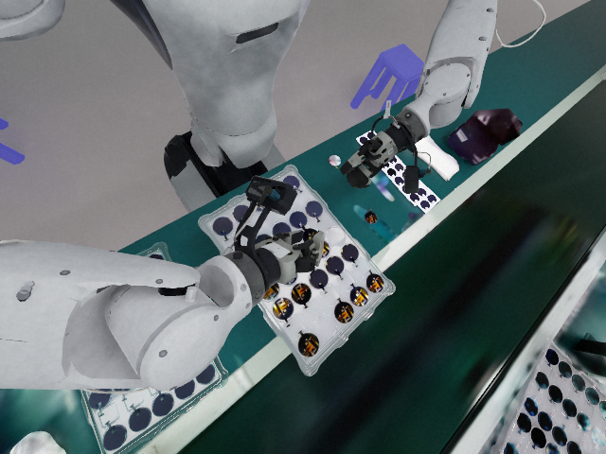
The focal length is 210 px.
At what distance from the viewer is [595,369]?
614mm

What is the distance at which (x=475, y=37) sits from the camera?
378 millimetres

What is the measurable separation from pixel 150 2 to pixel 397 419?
3.047 ft

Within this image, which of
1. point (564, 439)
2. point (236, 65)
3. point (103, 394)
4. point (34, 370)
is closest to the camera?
point (34, 370)

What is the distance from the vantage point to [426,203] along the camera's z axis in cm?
76.8

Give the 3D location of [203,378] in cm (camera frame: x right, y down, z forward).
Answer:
(-24.4, 37.1, 50.7)

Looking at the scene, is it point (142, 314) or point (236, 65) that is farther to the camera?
point (236, 65)

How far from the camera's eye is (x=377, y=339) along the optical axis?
610 mm

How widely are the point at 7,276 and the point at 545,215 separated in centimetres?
140.2

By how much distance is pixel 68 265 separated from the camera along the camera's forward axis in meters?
0.162

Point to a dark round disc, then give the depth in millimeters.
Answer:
(139, 422), 466 millimeters

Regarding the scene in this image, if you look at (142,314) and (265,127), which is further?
(265,127)

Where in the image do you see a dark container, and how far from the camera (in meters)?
(483,125), 0.754 meters

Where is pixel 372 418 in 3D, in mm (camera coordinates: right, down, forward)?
(184, 508, 549)

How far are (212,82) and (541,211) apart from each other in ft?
4.134

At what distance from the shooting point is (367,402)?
1.832 ft

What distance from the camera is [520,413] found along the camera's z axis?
0.596 meters

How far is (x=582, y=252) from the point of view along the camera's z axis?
826mm

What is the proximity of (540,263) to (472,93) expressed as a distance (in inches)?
31.13
